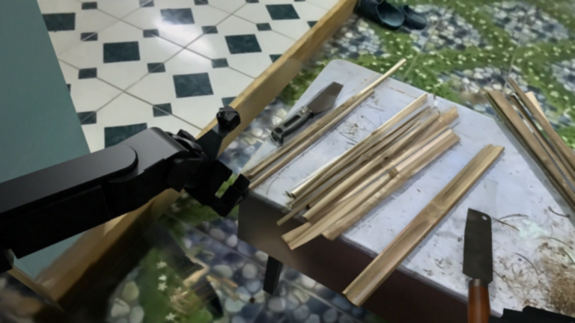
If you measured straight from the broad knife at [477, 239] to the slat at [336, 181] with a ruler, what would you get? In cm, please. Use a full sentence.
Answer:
The estimated distance from the slat at [336, 181] to the broad knife at [477, 239] is 28.6 cm.
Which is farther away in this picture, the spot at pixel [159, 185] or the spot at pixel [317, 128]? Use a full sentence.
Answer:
Between the spot at pixel [317, 128] and the spot at pixel [159, 185], the one that lies farther from the camera is the spot at pixel [317, 128].
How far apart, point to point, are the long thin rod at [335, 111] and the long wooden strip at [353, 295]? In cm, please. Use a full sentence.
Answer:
The segment joining the long thin rod at [335, 111] and the long wooden strip at [353, 295] has a length of 45.9 cm.
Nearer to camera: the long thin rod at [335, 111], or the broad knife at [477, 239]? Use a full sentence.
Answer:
In the comparison between the long thin rod at [335, 111] and the broad knife at [477, 239], the closer to the camera is the broad knife.
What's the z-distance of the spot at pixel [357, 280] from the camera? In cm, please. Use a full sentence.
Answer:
The depth of the spot at pixel [357, 280] is 69.3 cm.
